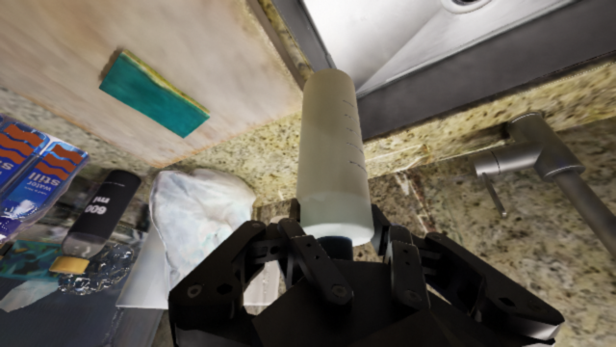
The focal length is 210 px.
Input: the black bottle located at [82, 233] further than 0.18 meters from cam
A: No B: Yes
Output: B: Yes
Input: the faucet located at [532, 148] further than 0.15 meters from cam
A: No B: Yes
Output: B: Yes
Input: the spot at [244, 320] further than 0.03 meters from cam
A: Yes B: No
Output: A: Yes
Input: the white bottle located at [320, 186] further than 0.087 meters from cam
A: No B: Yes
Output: B: Yes
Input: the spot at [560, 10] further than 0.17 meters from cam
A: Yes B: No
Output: A: Yes
